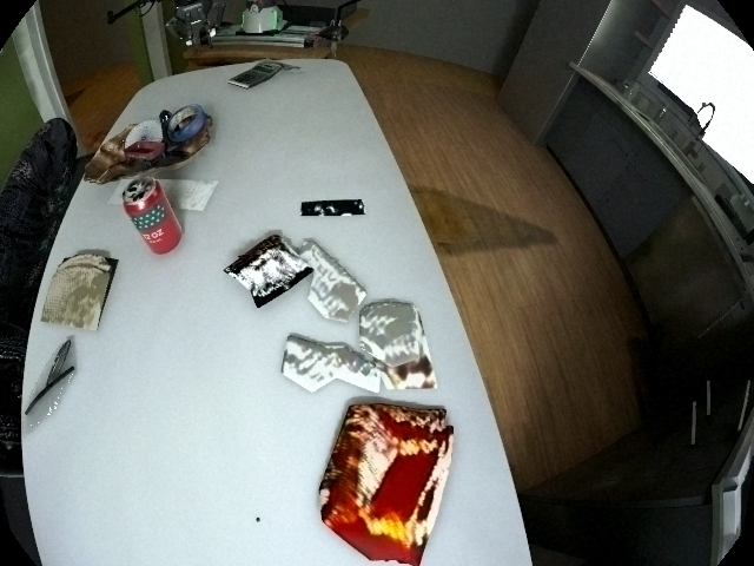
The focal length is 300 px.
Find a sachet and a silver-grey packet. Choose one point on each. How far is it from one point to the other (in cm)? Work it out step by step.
Sachet: at (298, 361), depth ≈ 36.7 cm
Silver-grey packet: at (379, 337), depth ≈ 39.9 cm
Difference across the image ≈ 10.6 cm
Depth difference = 39.9 − 36.7 = 3.2 cm
Distance = √(difference across the image² + depth difference²) = √(10.6² + 3.2²) = 11.1 cm
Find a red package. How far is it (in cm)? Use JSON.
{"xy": [383, 520], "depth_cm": 27.7}
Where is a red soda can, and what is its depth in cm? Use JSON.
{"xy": [151, 214], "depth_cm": 33.4}
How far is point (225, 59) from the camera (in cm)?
86.9
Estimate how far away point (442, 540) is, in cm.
28.0
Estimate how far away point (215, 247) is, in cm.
43.3
